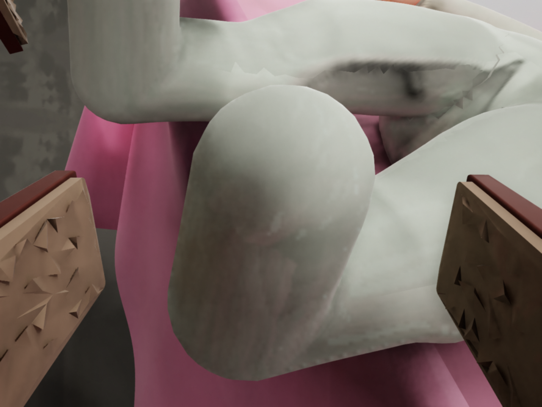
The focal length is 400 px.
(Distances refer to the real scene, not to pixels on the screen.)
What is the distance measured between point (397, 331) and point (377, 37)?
115mm

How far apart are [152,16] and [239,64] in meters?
0.038

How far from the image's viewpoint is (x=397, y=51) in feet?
0.512

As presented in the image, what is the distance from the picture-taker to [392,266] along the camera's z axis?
0.088 meters

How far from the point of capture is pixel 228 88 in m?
0.139

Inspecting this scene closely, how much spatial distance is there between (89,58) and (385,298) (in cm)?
10.1

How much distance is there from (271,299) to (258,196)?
0.064 ft

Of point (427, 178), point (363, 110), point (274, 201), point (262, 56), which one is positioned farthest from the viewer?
point (363, 110)

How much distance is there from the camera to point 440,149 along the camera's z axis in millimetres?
116

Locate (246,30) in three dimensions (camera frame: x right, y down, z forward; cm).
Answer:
(-0.9, -6.3, 14.7)

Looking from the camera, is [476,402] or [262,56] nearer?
[476,402]

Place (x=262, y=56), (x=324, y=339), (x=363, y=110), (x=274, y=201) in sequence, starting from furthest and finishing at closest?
(x=363, y=110)
(x=262, y=56)
(x=324, y=339)
(x=274, y=201)

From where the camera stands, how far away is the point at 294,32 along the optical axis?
153mm

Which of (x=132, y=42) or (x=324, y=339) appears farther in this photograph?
(x=132, y=42)

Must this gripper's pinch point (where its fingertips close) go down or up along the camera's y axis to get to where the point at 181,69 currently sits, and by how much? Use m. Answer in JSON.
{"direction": "up", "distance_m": 0.048}

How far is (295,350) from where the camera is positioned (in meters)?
0.079

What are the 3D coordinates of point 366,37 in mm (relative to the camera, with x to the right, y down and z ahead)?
(37, -64, 156)

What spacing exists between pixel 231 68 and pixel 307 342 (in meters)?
0.095

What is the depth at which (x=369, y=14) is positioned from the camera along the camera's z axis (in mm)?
163

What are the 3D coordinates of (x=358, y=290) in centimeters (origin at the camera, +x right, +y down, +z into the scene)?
(1.9, 1.8, 8.5)

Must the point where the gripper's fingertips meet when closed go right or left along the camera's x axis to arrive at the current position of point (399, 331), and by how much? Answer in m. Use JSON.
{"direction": "right", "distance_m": 0.030}

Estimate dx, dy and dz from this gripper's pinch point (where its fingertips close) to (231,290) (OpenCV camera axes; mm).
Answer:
(-6, 8, -11)

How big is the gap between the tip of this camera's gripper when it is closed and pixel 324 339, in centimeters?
2.8

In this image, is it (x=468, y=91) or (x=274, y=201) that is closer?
(x=274, y=201)

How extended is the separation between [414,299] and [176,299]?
52mm

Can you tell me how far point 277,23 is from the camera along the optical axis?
157mm

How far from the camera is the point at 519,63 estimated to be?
0.154 m
